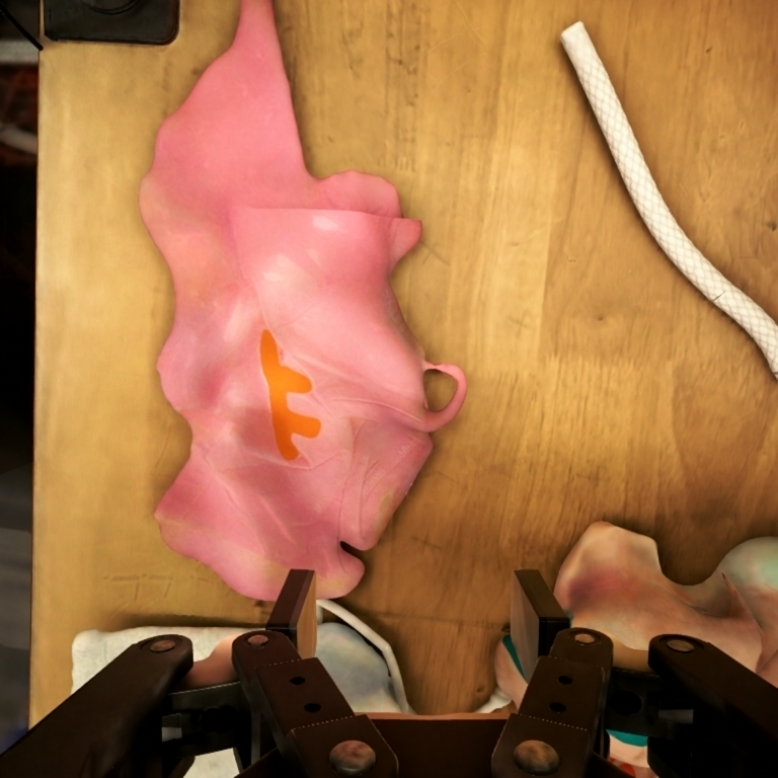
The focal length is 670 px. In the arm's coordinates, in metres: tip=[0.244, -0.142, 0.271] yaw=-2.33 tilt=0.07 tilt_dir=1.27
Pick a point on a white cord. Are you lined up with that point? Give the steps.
White cord: pixel (319, 612)
Going straight down, the gripper lands at: (422, 461)
Error right in the image ≈ -0.062 m
Error up in the image ≈ -0.099 m
Image right, in the arm's axes = (cos(yaw), sin(yaw)) = (cos(-2.33), sin(-2.33)) = (-0.688, -0.725)
Image up, in the arm's axes = (-sin(yaw), cos(yaw)) = (0.725, -0.688)
Move = error right × image right + error up × image up = -0.062 × (-0.688, -0.725) + (-0.099) × (0.725, -0.688) = (-0.029, 0.113) m
Target = tip + move = (0.244, -0.142) + (-0.029, 0.113) = (0.215, -0.029) m
Distance to move = √((-0.029)² + 0.113²) = 0.117 m
Lined up (within 0.02 m)? 0.117 ≥ 0.02, so no
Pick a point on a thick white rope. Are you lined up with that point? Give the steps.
Thick white rope: pixel (685, 249)
Going straight down, the gripper lands at: (422, 461)
Error right in the image ≈ 0.140 m
Error up in the image ≈ 0.117 m
Image right, in the arm's axes = (cos(yaw), sin(yaw)) = (cos(-2.33), sin(-2.33)) = (-0.688, -0.725)
Image up, in the arm's axes = (-sin(yaw), cos(yaw)) = (0.725, -0.688)
Move = error right × image right + error up × image up = 0.140 × (-0.688, -0.725) + 0.117 × (0.725, -0.688) = (-0.011, -0.182) m
Target = tip + move = (0.244, -0.142) + (-0.011, -0.182) = (0.233, -0.324) m
Distance to move = √((-0.011)² + (-0.182)²) = 0.182 m
Lined up (within 0.02 m)? 0.182 ≥ 0.02, so no
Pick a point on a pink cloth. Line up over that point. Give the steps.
Pink cloth: pixel (239, 214)
Going straight down, the gripper lands at: (422, 461)
Error right in the image ≈ -0.094 m
Error up in the image ≈ 0.133 m
Image right, in the arm's axes = (cos(yaw), sin(yaw)) = (cos(-2.33), sin(-2.33)) = (-0.688, -0.725)
Image up, in the arm's axes = (-sin(yaw), cos(yaw)) = (0.725, -0.688)
Move = error right × image right + error up × image up = -0.094 × (-0.688, -0.725) + 0.133 × (0.725, -0.688) = (0.161, -0.023) m
Target = tip + move = (0.244, -0.142) + (0.161, -0.023) = (0.405, -0.165) m
Distance to move = √(0.161² + (-0.023)²) = 0.163 m
Already lined up (within 0.02 m)? 0.163 ≥ 0.02, so no
